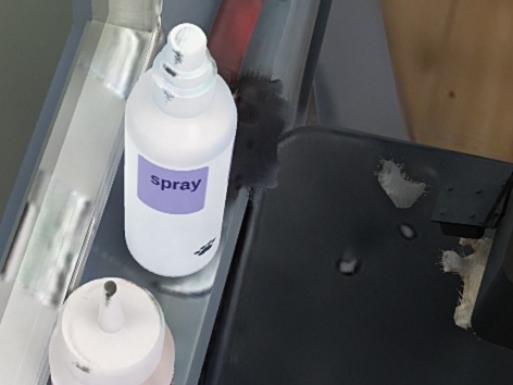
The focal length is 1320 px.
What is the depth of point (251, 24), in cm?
72.9
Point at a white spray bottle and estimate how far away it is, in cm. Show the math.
Location: (196, 153)
Edge pixels: (125, 168), (228, 178)
Size in the image = √((228 - 125)² + (178 - 168)²) = 103 px
Actual size ≈ 4.7 cm
Depth = focal length · actual size / size in the image = 1320 · 4.7 / 103 = 60.2 cm
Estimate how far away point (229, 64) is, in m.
0.715
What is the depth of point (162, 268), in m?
0.663
